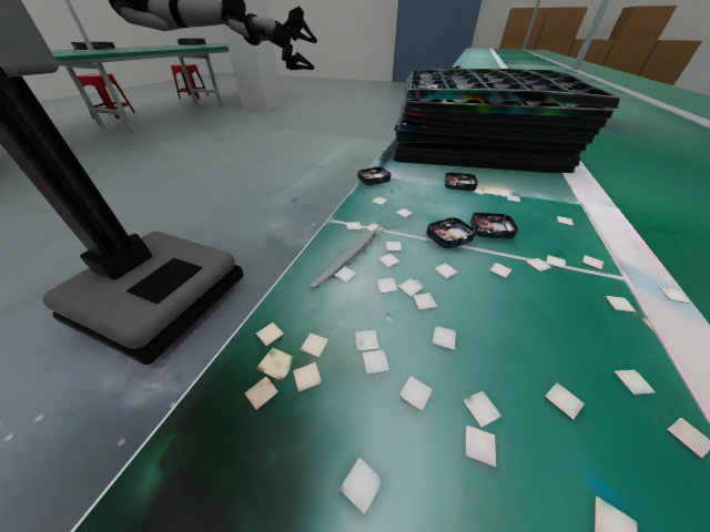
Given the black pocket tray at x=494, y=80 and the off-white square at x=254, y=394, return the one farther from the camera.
black pocket tray
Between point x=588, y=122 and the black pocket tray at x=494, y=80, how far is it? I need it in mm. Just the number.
176
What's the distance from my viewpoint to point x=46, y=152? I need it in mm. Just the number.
751
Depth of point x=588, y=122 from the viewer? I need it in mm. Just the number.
380
